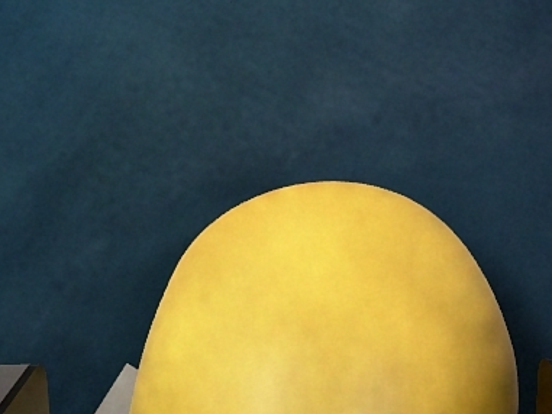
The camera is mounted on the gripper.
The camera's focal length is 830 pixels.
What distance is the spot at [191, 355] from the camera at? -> 13.5 cm
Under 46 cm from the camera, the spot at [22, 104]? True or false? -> True
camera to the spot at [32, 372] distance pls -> 13.6 cm
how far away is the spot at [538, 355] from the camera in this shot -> 19.9 cm
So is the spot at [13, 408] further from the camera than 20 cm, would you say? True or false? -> False
